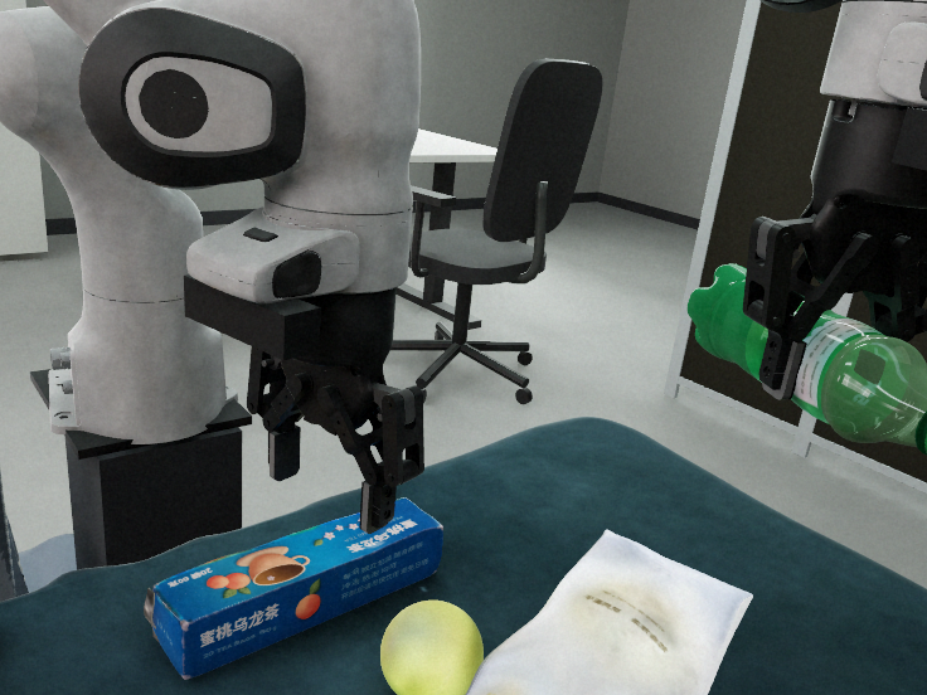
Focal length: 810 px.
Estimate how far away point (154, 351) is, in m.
0.771
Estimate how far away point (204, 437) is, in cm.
82.3
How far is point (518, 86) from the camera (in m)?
2.270
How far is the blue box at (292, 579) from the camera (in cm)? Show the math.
True size ≈ 21.4 cm
Edge pixels: (156, 638), (435, 518)
Apparent size = √((435 - 156)² + (638 - 518)²) = 304 px
Distance = focal length × true size / apparent size = 810 × 21.4 / 304 = 57.0 cm
